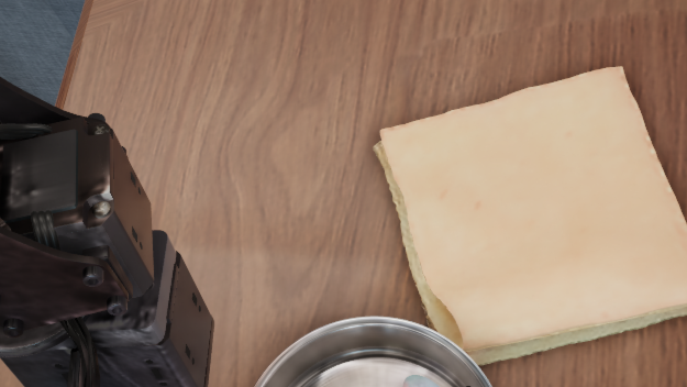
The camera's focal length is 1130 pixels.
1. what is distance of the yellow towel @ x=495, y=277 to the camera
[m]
Around 0.43 metres.
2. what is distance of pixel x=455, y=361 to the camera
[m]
Around 0.41 metres.
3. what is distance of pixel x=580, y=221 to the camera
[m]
Around 0.44 metres.
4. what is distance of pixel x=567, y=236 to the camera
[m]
Around 0.44 metres.
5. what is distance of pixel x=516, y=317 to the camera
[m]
Around 0.42 metres.
